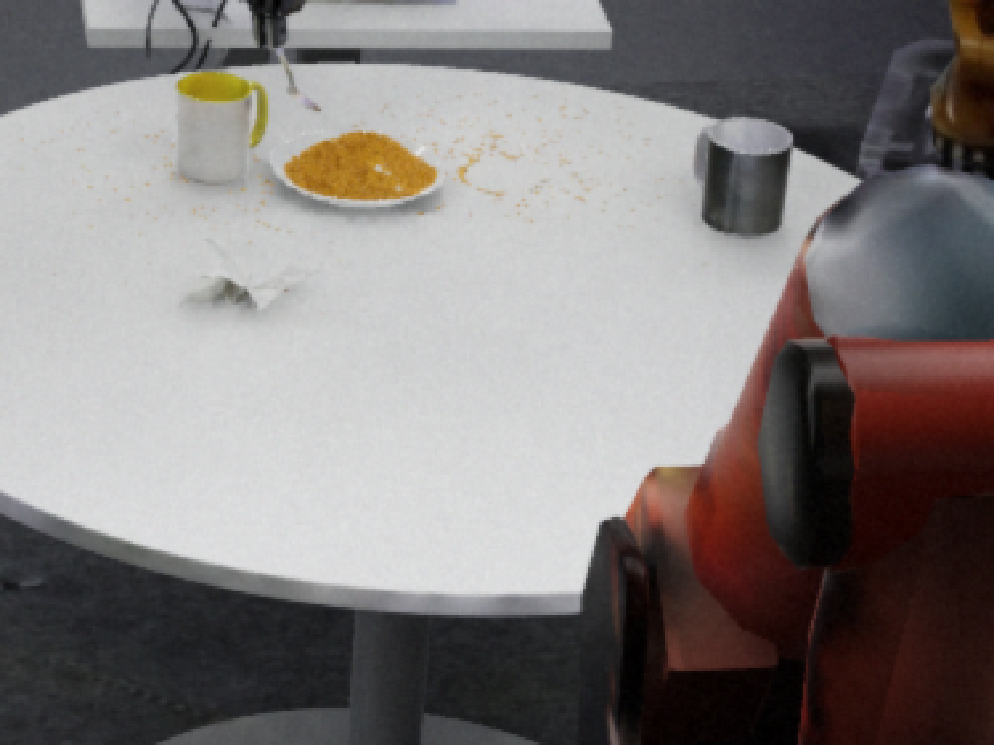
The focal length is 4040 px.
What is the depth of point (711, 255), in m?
4.20
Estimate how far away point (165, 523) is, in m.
3.63
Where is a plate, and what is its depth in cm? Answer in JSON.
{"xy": [316, 136], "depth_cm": 437.6}
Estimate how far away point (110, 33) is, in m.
4.58
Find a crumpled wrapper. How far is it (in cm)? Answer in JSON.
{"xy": [229, 271], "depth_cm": 400.5}
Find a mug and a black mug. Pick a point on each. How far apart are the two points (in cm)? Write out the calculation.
Mug: pixel (205, 155), depth: about 426.7 cm
Black mug: pixel (740, 165), depth: about 420.4 cm
Difference across the image: about 56.0 cm
Depth difference = 426.7 - 420.4 = 6.3 cm
Total distance = sqrt(difference across the image^2 + depth difference^2) = sqrt(56.0^2 + 6.3^2) = 56.4 cm
